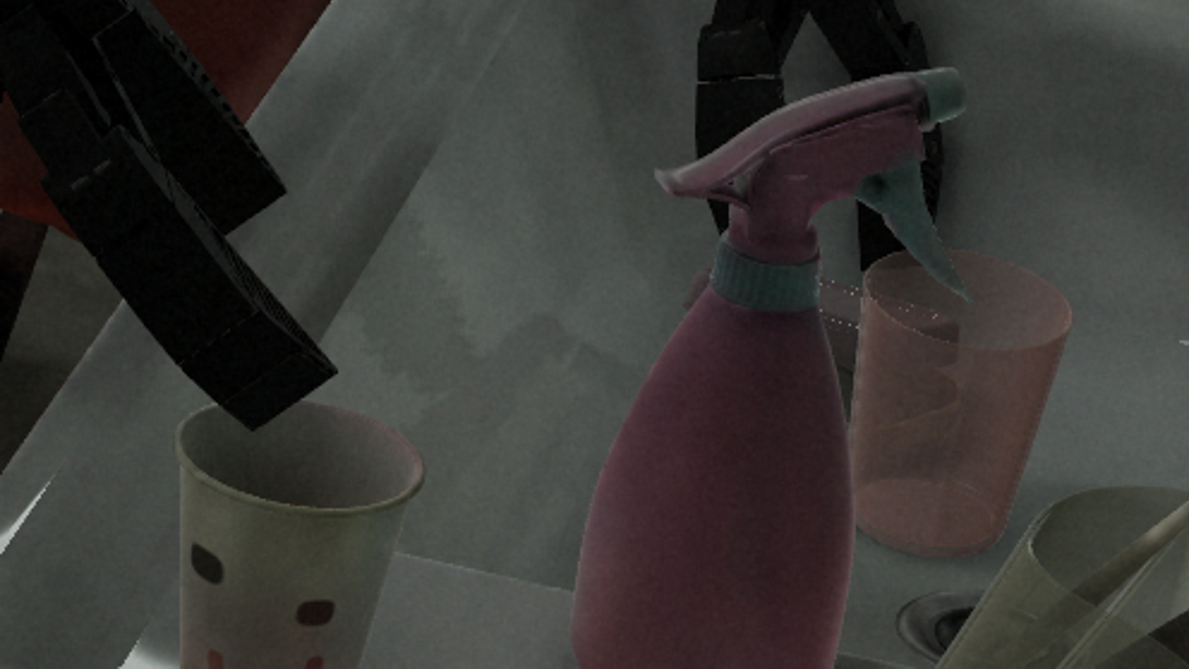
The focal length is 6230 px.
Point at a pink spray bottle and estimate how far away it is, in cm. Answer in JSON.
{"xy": [698, 509], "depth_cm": 185.1}
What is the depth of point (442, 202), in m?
2.26
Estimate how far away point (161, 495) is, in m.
1.96
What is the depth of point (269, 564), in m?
1.79
